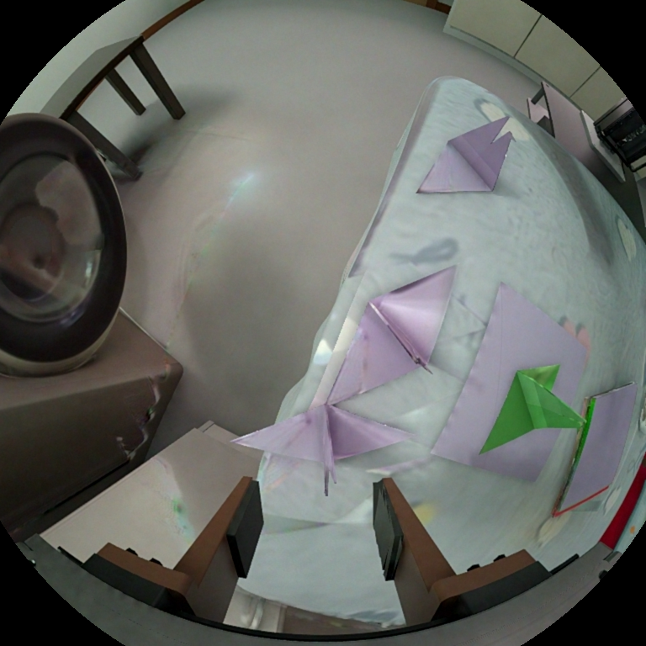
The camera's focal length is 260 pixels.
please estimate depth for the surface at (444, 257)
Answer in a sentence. I'd estimate 0.183 m.
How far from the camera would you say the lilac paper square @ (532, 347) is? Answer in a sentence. Its depth is about 0.176 m.
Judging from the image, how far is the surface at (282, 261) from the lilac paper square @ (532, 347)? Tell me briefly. Just about 0.611 m.
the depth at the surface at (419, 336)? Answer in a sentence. That's 0.178 m.
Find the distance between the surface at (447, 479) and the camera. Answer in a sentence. It's 0.175 m away.
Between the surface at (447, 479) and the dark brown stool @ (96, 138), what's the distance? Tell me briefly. approx 1.110 m
